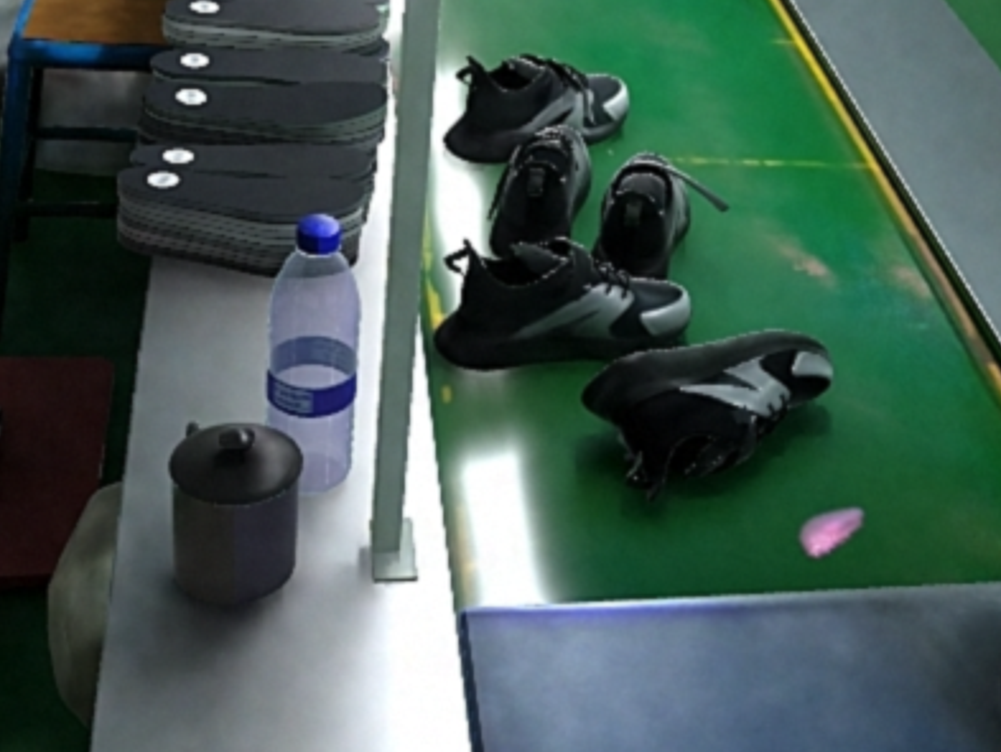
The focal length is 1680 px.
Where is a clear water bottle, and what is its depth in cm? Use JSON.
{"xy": [322, 350], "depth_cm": 123.0}
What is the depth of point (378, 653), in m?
1.172
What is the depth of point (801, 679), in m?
1.216
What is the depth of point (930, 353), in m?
1.666
